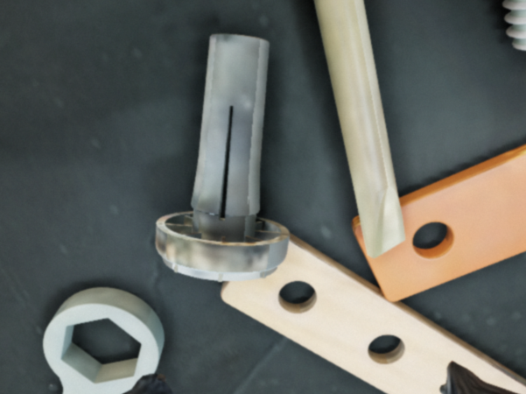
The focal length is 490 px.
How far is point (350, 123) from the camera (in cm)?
12.3
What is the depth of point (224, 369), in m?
0.174
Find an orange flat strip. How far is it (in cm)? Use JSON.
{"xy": [498, 202], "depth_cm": 14.1}
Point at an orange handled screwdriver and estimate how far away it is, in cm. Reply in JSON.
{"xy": [385, 208], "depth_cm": 13.2}
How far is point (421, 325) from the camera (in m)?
0.158
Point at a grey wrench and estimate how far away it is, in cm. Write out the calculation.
Location: (138, 319)
Edge pixels: (50, 365), (160, 321)
Size in the image = sqrt((160 - 50)**2 + (365 - 321)**2) = 118 px
Actual size ~ 3.9 cm
Distance = focal length * actual size / size in the image = 490 * 3.9 / 118 = 16.2 cm
